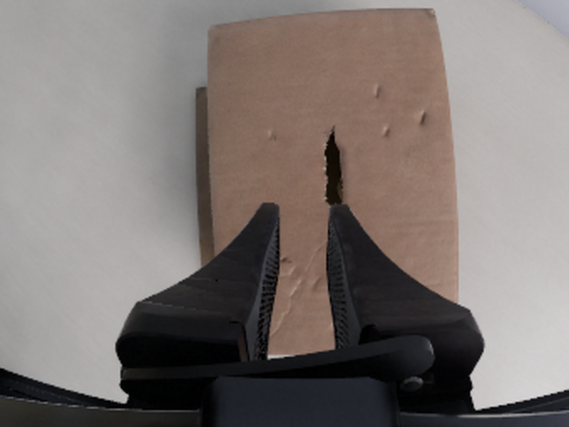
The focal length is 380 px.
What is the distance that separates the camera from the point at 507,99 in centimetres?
26.7

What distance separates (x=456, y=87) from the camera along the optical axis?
27.5 centimetres

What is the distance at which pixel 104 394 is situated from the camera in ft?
1.154

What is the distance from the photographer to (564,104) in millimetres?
257

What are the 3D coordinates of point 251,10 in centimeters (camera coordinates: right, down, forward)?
(-3.2, -17.9, 29.9)

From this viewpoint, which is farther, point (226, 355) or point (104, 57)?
point (104, 57)

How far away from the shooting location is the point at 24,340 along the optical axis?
14.55 inches

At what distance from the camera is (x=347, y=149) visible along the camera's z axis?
190 mm

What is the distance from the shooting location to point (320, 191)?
0.637 ft

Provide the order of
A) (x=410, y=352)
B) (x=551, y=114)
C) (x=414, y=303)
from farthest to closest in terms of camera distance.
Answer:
(x=551, y=114) → (x=414, y=303) → (x=410, y=352)

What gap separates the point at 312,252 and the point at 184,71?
214 millimetres

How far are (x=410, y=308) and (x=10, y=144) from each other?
461mm

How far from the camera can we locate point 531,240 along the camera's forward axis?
27.1cm

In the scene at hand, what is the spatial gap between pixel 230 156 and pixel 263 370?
16.1cm

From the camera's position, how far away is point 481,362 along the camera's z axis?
284mm

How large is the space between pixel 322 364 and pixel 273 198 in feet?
0.501

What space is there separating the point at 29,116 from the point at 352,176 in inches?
14.65

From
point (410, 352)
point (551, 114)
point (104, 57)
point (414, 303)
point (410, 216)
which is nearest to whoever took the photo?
point (410, 352)

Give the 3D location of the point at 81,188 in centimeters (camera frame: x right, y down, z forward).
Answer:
(-20.4, -2.2, 33.8)

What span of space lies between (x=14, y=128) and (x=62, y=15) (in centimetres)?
14.0

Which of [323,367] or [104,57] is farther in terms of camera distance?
[104,57]

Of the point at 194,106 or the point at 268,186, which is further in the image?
the point at 194,106

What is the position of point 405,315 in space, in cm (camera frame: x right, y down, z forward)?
(2.1, 1.8, 6.3)
